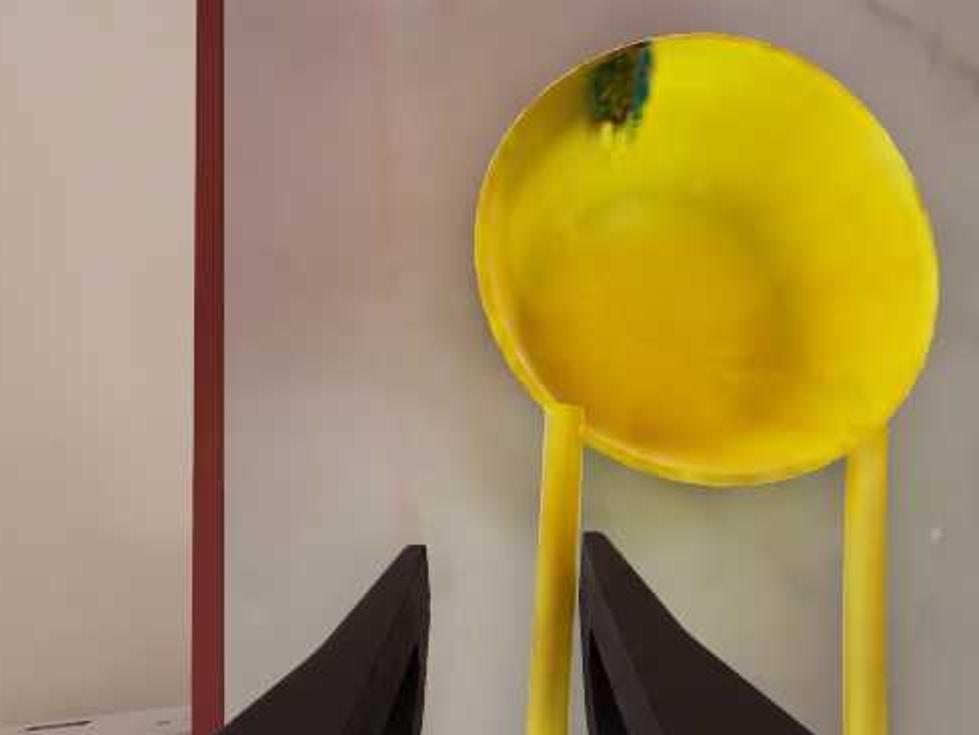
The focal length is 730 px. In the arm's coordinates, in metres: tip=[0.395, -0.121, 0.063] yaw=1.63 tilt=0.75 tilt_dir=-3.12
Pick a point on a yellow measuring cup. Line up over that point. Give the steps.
Yellow measuring cup: at (609, 245)
Going straight down, the gripper lands at: (498, 566)
Offset right in the picture ≈ 0.025 m
Offset up in the picture ≈ 0.073 m
Picture right, in the arm's axes = (cos(yaw), sin(yaw)) = (cos(1.63), sin(1.63)) = (-0.059, 0.998)
Picture up, in the arm's axes = (-sin(yaw), cos(yaw)) = (-0.998, -0.059)
Move = offset right × picture right + offset up × picture up = 0.025 × (-0.059, 0.998) + 0.073 × (-0.998, -0.059) = (-0.074, 0.021) m
Goal = tip + move = (0.395, -0.121) + (-0.074, 0.021) = (0.321, -0.100) m
Length of the move = √((-0.074)² + 0.021²) = 0.077 m
Lined up to begin with (within 0.02 m)? 0.077 ≥ 0.02, so no
